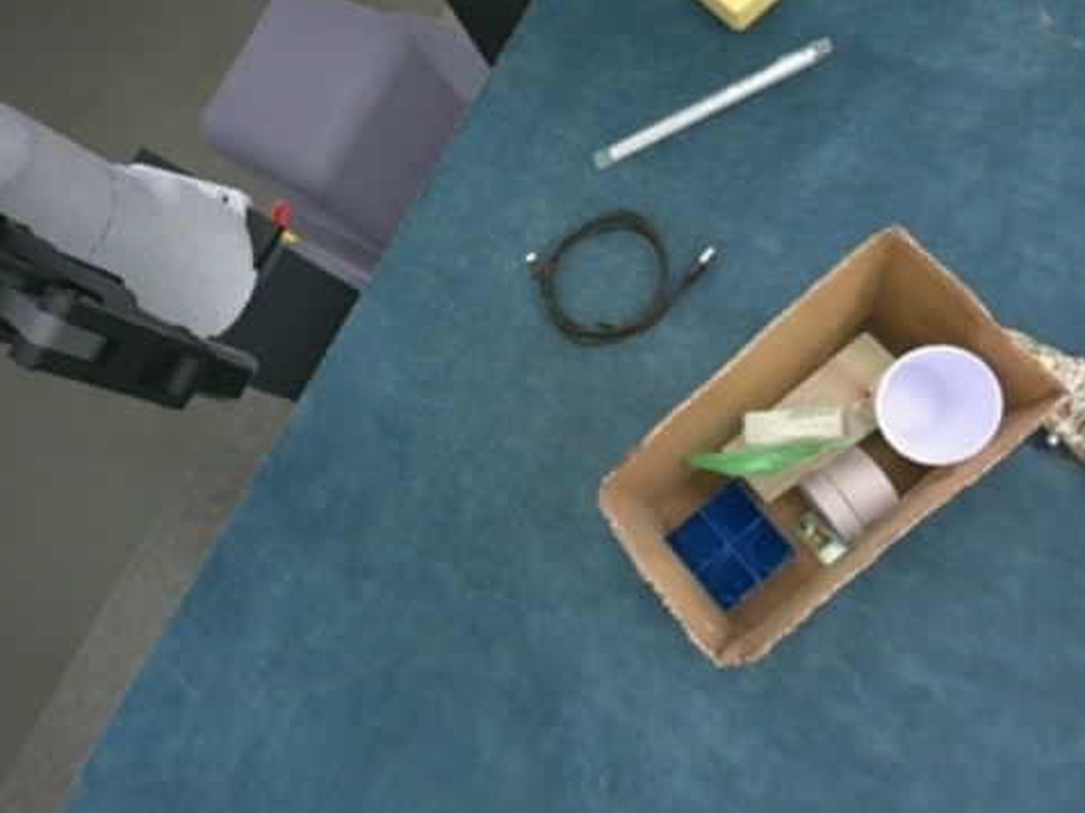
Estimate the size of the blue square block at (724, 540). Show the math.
Actual size ~ 6.6 cm
Endpoints: (697, 507), (761, 584)
Size in pixels = sqrt((761 - 697)**2 + (584 - 507)**2) = 100 px
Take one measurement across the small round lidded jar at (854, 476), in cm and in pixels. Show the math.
Actual size ~ 4.9 cm
Endpoints: (838, 455), (884, 514)
Size in pixels = sqrt((884 - 838)**2 + (514 - 455)**2) = 75 px
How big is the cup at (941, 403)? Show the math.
Actual size ~ 7.0 cm
Endpoints: (884, 432), (993, 378)
Size in pixels = sqrt((993 - 884)**2 + (432 - 378)**2) = 122 px
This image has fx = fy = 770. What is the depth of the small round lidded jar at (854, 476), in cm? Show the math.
Distance from the camera = focal length * actual size / size in pixels = 770 * 4.9 / 75 = 50.3 cm
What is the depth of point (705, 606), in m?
0.493
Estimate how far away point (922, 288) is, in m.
0.468
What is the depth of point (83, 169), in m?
0.576
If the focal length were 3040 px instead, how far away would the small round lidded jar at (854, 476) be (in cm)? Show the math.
Distance from the camera = focal length * actual size / size in pixels = 3040 * 4.9 / 75 = 198.6 cm
